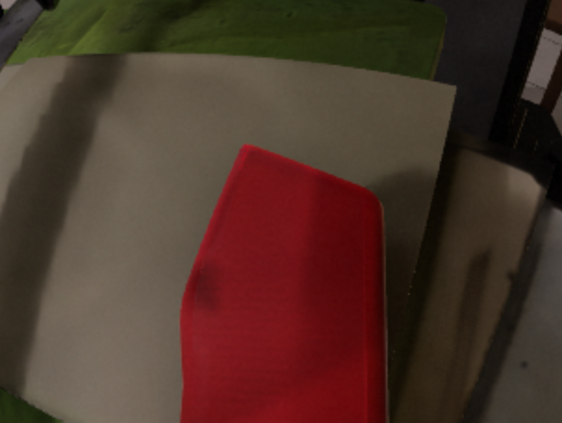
<question>If I'm looking through this camera, how far away is the spot at (166, 264)? Reply in plain English.</question>
<answer>It's 11.5 centimeters away.</answer>
<question>The spot at (184, 397) vs the spot at (403, 286): is the first one farther from the camera? Yes or no?</question>
<answer>no</answer>
<question>Need depth of the spot at (203, 140) from the camera. Reply in plain English.</question>
<answer>The depth is 13.9 centimeters.</answer>
<question>Compute the norm of the vector from the spot at (184, 78) to the spot at (166, 264). Reply in plain English.</question>
<answer>They're about 7.5 centimeters apart.</answer>
<question>From where the camera stands, is the spot at (319, 179) or the spot at (184, 78) closer? Reply in plain English.</question>
<answer>That would be the spot at (319, 179).</answer>
<question>Find the distance between the spot at (76, 49) and the camera. Reply in plain English.</question>
<answer>The spot at (76, 49) sits about 21.0 centimeters away.</answer>
